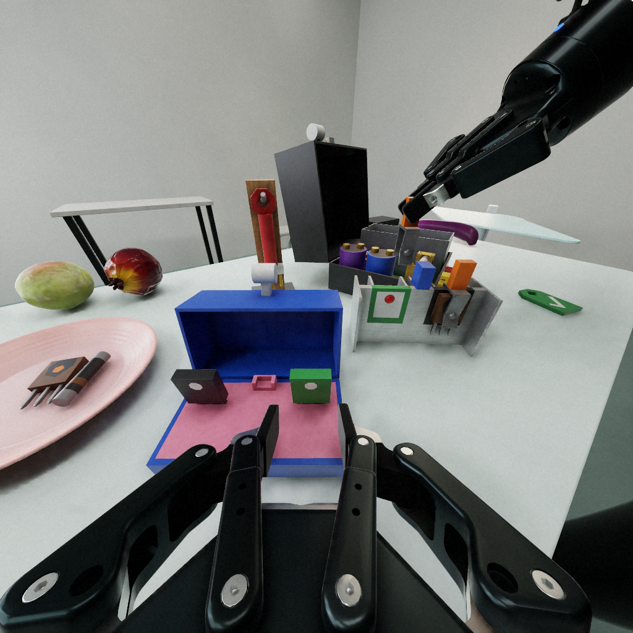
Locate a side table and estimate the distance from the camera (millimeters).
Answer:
[157, 204], 1400 millimeters

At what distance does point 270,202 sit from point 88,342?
28.4 cm

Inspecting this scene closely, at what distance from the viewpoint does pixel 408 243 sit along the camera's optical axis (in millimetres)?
251

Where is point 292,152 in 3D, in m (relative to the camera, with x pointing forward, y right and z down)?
(0.319, -0.035, -0.238)

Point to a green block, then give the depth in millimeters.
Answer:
[314, 392], 167 millimeters

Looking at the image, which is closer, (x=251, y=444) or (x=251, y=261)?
(x=251, y=444)

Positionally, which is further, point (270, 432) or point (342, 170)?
point (342, 170)

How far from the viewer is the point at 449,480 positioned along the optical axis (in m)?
0.08

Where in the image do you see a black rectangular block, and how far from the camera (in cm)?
[192,381], 15.7 cm

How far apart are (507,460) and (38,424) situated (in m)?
0.38

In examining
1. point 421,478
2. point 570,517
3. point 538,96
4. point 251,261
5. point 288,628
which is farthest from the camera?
point 570,517

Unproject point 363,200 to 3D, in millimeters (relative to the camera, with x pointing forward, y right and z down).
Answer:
(463, 100, -245)

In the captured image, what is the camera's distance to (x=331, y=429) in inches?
6.52

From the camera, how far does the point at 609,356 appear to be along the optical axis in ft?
0.85

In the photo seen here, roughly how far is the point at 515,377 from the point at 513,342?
6.8 cm

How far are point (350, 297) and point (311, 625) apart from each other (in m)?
0.35

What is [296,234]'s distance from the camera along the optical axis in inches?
15.09

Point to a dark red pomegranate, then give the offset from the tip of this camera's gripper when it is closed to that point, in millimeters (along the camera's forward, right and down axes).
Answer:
(125, 275), offset (188, -289, -132)

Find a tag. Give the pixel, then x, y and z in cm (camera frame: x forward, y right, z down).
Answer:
(570, 308), at (33.3, 38.6, -1.2)

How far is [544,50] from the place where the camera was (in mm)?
168

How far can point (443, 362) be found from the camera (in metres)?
0.25

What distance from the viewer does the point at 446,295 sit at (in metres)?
0.23
